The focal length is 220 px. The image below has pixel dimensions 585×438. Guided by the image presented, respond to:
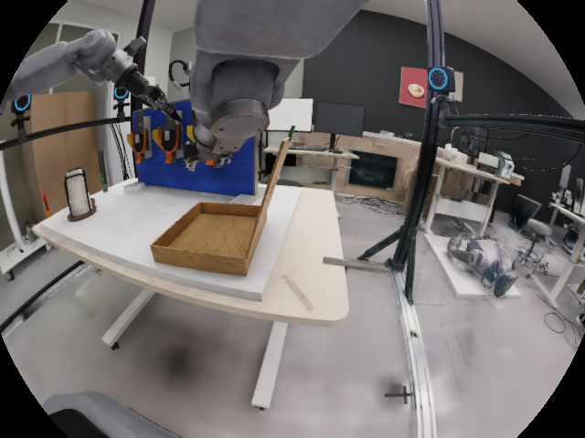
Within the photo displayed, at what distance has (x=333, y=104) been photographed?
1.837 m

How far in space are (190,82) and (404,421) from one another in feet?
3.428

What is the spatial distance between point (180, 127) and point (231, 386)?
2.888ft

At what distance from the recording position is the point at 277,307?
27.2cm

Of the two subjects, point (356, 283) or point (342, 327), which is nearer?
point (342, 327)

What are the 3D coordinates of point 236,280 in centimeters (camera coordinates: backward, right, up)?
(-29.1, -8.0, -8.7)

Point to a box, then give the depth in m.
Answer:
(205, 244), 0.357 m

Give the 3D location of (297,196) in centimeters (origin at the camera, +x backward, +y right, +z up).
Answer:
(-64.3, 1.5, 6.7)

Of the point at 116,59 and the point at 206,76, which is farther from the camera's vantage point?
the point at 116,59

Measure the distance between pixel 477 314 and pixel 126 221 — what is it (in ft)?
5.633

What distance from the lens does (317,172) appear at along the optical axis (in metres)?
2.129

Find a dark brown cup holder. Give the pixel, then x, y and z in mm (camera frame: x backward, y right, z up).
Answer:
(69,216), at (-388, -645, 7)

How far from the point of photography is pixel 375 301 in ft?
3.543

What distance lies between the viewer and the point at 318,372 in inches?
27.57

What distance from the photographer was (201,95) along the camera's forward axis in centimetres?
16.2

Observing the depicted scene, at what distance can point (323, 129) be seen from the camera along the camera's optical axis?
1954 millimetres

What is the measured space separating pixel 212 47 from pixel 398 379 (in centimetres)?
105.7

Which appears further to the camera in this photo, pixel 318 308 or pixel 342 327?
pixel 342 327

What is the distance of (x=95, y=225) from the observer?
15.05 inches
